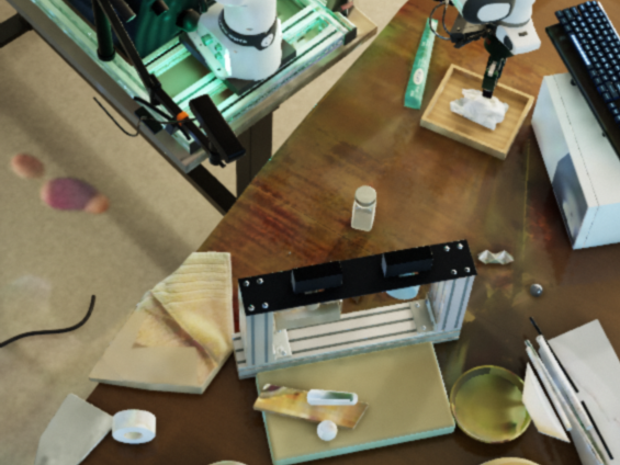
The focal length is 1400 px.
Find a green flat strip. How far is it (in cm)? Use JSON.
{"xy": [423, 64], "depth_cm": 314.7}
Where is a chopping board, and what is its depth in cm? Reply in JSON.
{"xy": [405, 381], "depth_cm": 271.4}
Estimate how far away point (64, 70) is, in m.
4.038
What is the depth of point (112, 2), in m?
2.981
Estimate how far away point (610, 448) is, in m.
2.603
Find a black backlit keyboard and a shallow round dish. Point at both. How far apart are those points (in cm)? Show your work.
Black backlit keyboard: pixel (579, 52), depth ≈ 290.8 cm
Shallow round dish: pixel (492, 418), depth ≈ 271.7 cm
Difference in the image plane ≈ 76.0 cm
Depth difference = 290.8 - 271.7 = 19.1 cm
Distance = √(difference in the image plane² + depth difference²) = √(76.0² + 19.1²) = 78.4 cm
